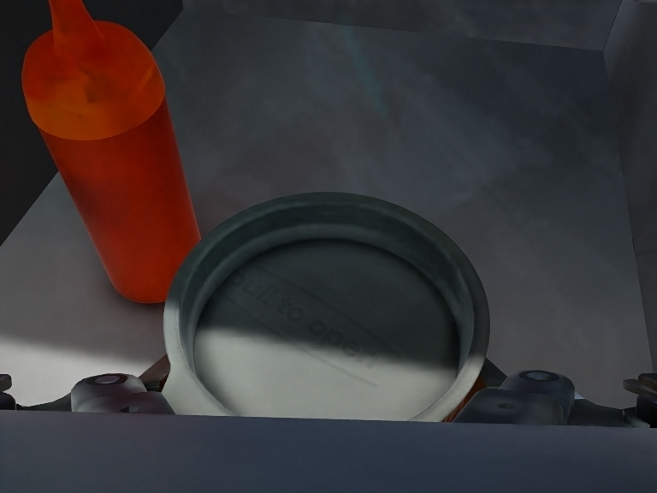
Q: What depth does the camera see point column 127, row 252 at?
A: roughly 18.7 cm
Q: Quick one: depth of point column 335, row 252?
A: roughly 14.7 cm
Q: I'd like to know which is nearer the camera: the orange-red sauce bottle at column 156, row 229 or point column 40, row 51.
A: point column 40, row 51
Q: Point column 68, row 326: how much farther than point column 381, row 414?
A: roughly 8.8 cm
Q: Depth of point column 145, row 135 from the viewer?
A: roughly 15.8 cm
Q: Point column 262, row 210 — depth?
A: roughly 13.9 cm
